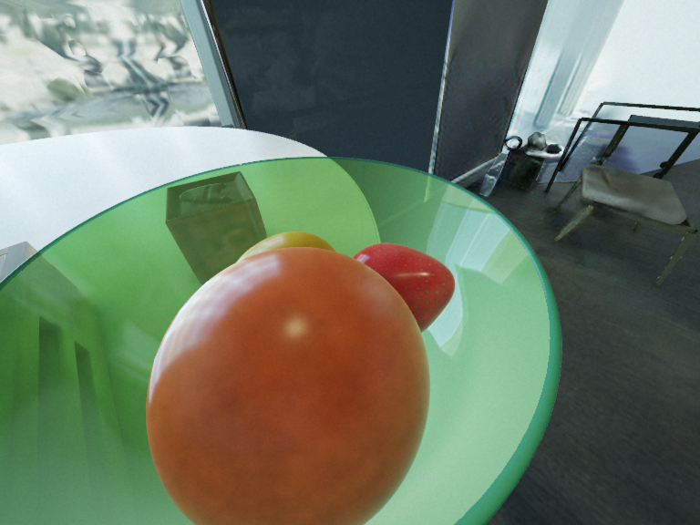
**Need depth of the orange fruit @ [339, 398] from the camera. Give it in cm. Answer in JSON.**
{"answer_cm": 4.3}

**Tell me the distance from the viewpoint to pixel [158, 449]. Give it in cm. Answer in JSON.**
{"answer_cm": 4.5}

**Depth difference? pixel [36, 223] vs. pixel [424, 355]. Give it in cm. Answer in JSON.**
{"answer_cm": 20.9}

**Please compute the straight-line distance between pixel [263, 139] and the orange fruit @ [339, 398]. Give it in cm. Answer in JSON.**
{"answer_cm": 50.4}

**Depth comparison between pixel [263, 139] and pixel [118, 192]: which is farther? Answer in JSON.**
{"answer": "pixel [263, 139]"}

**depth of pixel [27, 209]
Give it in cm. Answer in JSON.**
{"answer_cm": 29.5}

